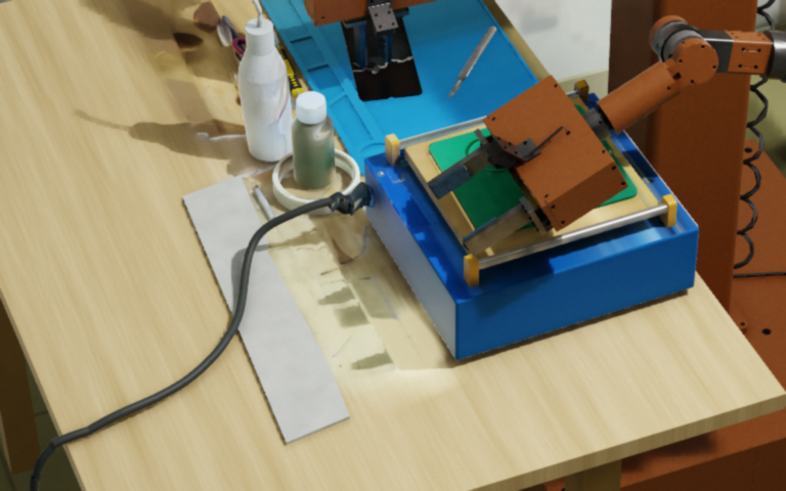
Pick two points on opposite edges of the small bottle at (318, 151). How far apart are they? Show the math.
Physical size ≈ 4.8 cm
Edges: (292, 153), (334, 151)
Size in pixels = √((334 - 292)² + (153 - 151)²) = 42 px
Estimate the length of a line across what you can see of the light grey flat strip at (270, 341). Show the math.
Physical size ≈ 7.4 cm
Edges: (247, 351), (308, 326)
Size in pixels = √((308 - 247)² + (351 - 326)²) = 66 px
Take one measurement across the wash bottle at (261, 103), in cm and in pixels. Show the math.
Physical size ≈ 5.7 cm
Edges: (241, 105), (290, 101)
Size in pixels = √((290 - 241)² + (105 - 101)²) = 49 px
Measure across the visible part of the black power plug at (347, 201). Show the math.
Physical size ≈ 5.1 cm
Edges: (330, 208), (373, 192)
Size in pixels = √((373 - 330)² + (208 - 192)²) = 46 px
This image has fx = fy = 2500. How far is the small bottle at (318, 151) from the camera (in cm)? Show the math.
Distance from the camera = focal length × physical size / size in pixels = 2500 × 4.8 / 42 = 285.7 cm
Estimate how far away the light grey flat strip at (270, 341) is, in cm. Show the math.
Distance from the camera = focal length × physical size / size in pixels = 2500 × 7.4 / 66 = 280.3 cm
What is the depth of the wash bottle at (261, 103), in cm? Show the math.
Distance from the camera = focal length × physical size / size in pixels = 2500 × 5.7 / 49 = 290.8 cm
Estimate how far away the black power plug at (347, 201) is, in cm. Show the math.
Distance from the camera = focal length × physical size / size in pixels = 2500 × 5.1 / 46 = 277.2 cm
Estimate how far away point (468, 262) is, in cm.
259.6
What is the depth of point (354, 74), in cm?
303.8
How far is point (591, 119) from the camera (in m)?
2.57
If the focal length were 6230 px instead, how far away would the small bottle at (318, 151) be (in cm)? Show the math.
Distance from the camera = focal length × physical size / size in pixels = 6230 × 4.8 / 42 = 712.0 cm
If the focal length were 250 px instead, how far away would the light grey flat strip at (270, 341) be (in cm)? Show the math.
Distance from the camera = focal length × physical size / size in pixels = 250 × 7.4 / 66 = 28.0 cm
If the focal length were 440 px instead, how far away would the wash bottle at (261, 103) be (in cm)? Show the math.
Distance from the camera = focal length × physical size / size in pixels = 440 × 5.7 / 49 = 51.2 cm
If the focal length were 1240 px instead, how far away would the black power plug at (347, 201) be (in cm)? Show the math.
Distance from the camera = focal length × physical size / size in pixels = 1240 × 5.1 / 46 = 137.5 cm
